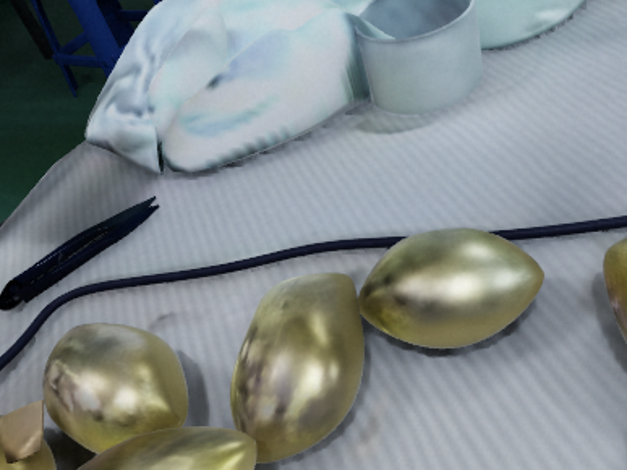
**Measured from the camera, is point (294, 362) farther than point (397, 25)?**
no

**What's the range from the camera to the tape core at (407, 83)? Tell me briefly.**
Maybe 40.0 cm.

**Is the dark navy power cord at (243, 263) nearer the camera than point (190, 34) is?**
yes

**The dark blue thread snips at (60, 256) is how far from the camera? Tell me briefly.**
39.2 cm.

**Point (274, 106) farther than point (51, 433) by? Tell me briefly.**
Close to 11.4 cm.

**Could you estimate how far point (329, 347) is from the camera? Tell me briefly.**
24.4 cm or so.

